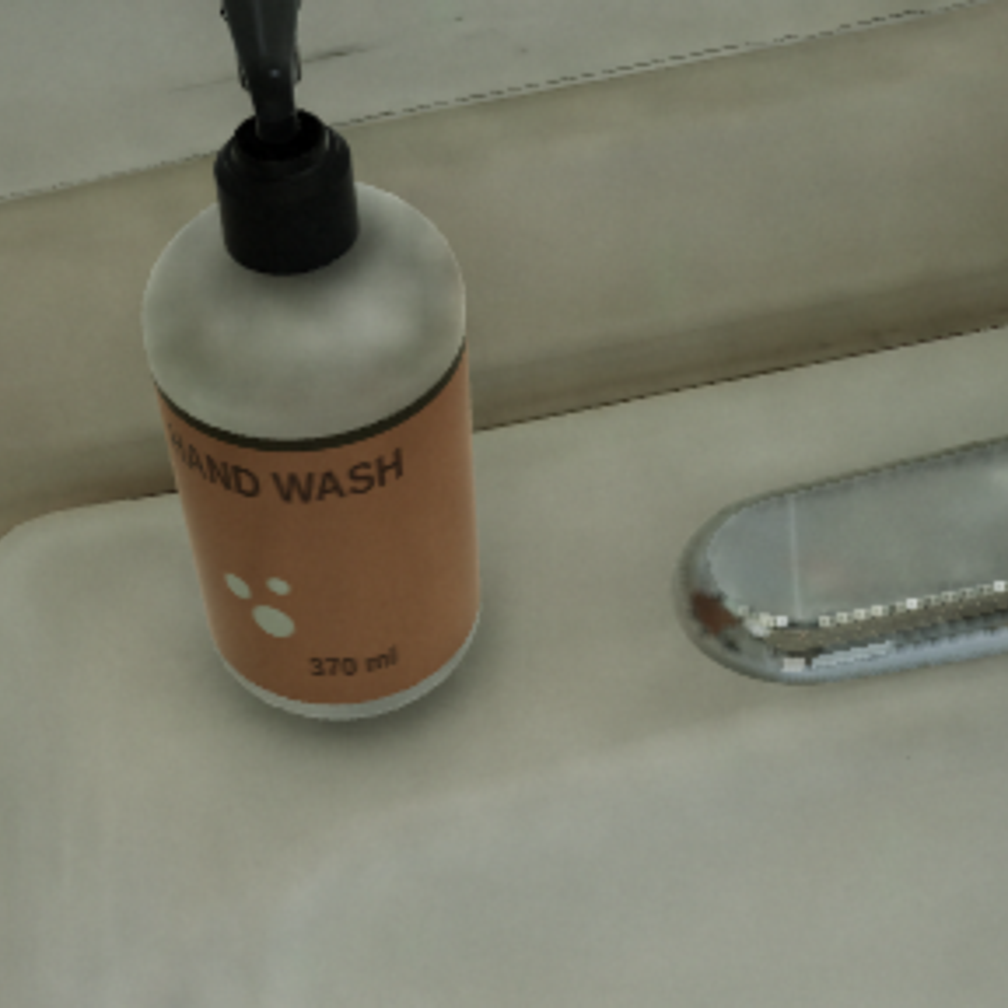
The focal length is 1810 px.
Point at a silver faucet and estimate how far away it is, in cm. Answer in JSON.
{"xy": [908, 579], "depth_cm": 41.8}
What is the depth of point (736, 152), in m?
0.465
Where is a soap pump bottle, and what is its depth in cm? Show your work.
Pixel: (348, 547)
Edges: (150, 366), (468, 349)
Size in the image = sqrt((468 - 150)**2 + (366 - 349)**2) = 318 px
Real size ~ 6.5 cm
Depth = focal length * real size / size in the image = 1810 * 6.5 / 318 = 37.0 cm
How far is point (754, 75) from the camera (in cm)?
45.6
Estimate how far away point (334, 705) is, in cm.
41.8
